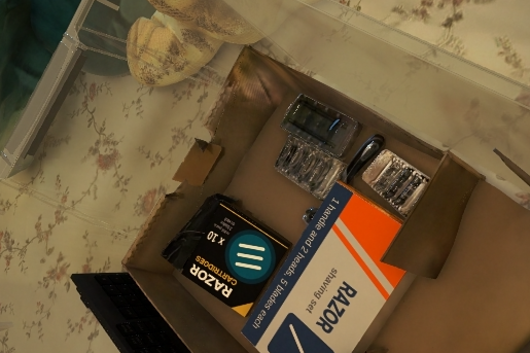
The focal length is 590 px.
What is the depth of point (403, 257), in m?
0.490
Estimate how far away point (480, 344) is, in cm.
50.0
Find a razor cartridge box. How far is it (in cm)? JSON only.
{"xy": [243, 244], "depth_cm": 64.2}
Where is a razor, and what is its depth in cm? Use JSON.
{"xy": [357, 166], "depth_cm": 59.8}
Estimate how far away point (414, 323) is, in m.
0.537
